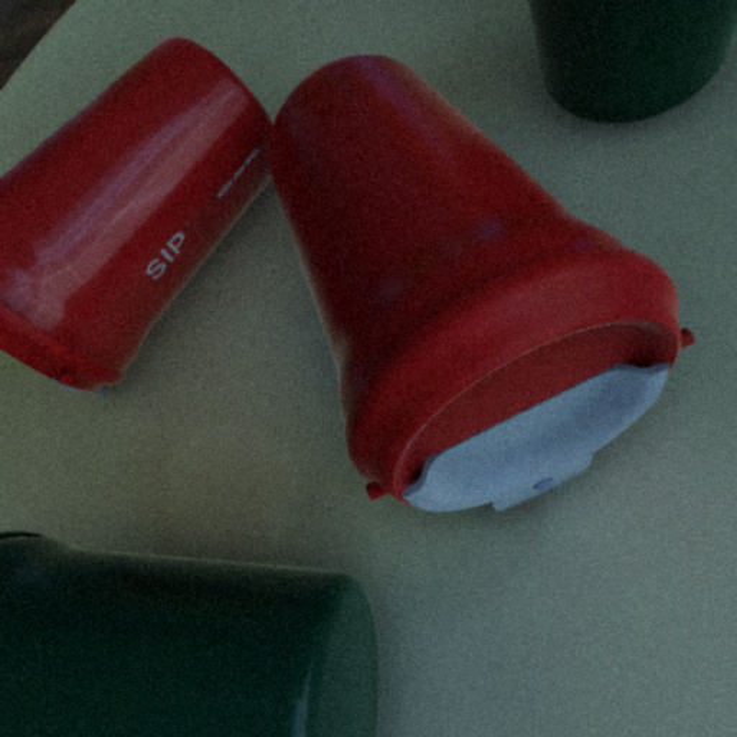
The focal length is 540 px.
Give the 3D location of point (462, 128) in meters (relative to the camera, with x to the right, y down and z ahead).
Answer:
(0.026, -0.066, 0.149)

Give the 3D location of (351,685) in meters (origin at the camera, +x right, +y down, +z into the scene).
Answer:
(-0.004, 0.085, 0.144)

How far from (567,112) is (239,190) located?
13.5 centimetres

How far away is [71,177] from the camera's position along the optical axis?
0.191 metres

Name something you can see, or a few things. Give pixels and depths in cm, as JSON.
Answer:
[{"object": "red tumbler", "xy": [138, 220], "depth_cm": 19.9}]

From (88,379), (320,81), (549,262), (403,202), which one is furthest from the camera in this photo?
(88,379)

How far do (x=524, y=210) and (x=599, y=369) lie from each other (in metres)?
0.044

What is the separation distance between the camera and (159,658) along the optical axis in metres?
0.129

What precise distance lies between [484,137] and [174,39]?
14.0 centimetres

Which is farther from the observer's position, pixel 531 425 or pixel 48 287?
pixel 48 287

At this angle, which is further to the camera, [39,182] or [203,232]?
[203,232]

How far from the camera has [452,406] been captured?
12.0 cm

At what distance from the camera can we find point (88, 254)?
0.632ft

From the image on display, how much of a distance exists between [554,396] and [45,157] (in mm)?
194

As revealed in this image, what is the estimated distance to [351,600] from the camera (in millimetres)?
150

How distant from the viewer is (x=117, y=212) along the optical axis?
195 mm

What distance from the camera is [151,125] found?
0.653 ft

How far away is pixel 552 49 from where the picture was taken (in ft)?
0.610
